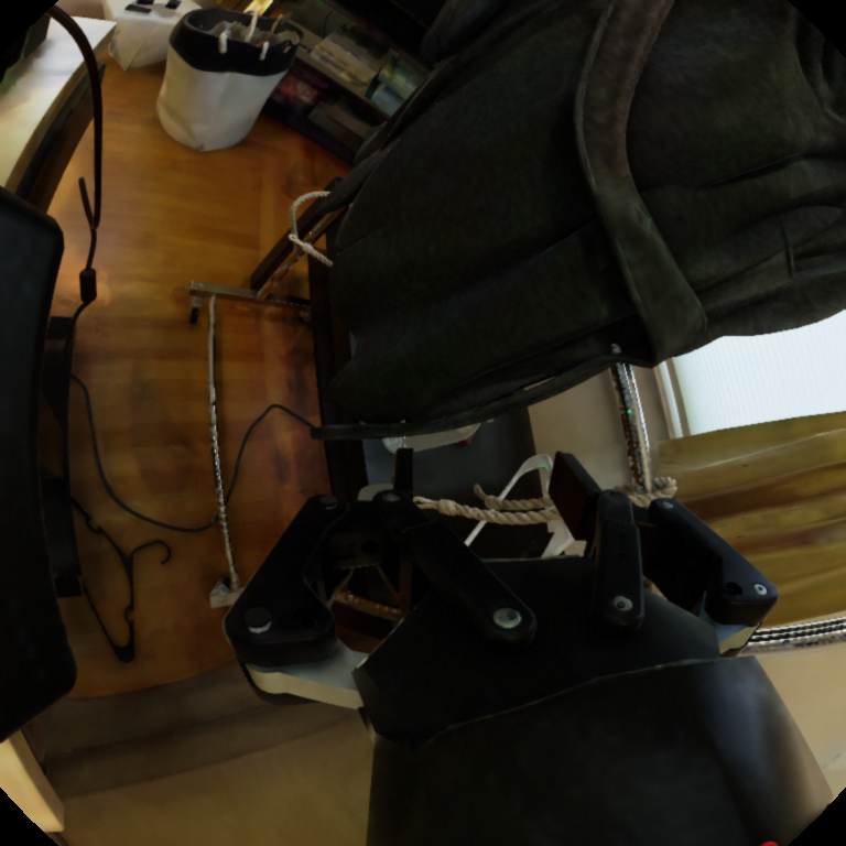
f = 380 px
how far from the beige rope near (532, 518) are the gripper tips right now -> around 198 mm
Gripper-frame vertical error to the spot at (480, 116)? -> 257 mm up
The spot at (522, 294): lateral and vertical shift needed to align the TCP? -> 63 mm right / 69 mm up
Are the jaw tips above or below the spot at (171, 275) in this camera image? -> below
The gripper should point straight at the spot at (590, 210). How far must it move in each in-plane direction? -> 115 mm right / 147 mm up
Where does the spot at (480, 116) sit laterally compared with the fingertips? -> 34 mm right
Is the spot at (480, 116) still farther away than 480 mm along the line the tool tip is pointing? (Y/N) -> N
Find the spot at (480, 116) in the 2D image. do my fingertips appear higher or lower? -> lower
